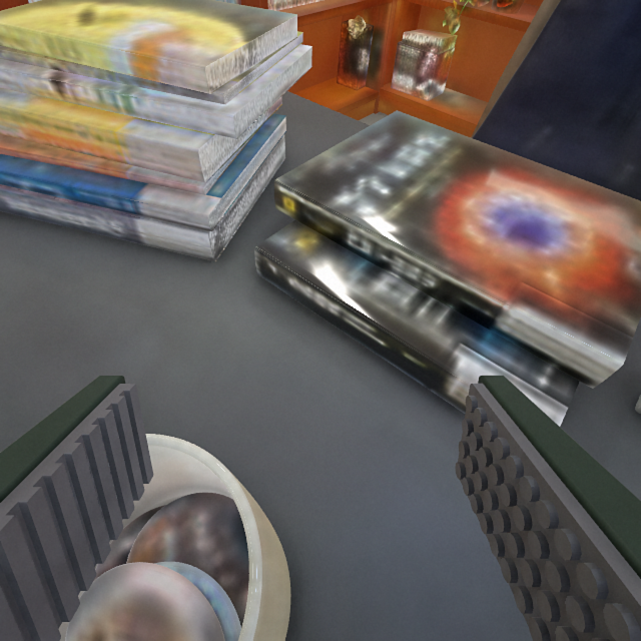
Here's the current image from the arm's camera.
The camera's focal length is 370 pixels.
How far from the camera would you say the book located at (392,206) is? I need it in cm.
25.6 cm
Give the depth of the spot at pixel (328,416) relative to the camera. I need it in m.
0.216 m
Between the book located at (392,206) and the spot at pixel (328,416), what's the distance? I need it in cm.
14.6 cm
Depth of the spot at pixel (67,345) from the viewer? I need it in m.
0.238 m
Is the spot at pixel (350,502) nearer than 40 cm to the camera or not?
yes
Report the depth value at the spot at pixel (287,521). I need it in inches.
7.1 in
